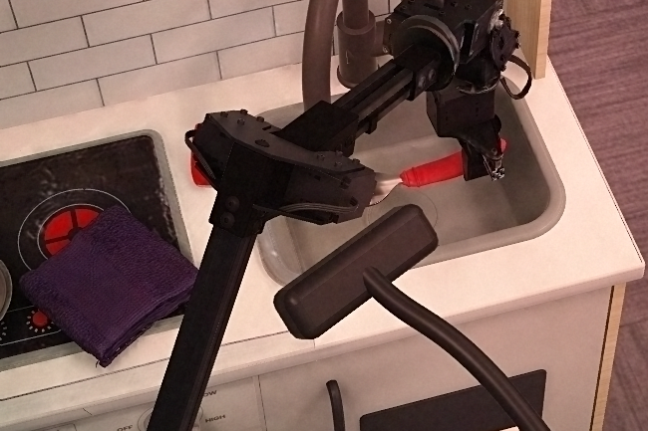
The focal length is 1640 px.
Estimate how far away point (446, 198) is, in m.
1.38
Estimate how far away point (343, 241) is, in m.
1.35
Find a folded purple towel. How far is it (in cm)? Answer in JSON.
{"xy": [98, 274], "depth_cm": 122.9}
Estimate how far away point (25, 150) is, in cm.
133.5
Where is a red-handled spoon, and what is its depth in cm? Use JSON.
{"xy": [433, 170], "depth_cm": 128.2}
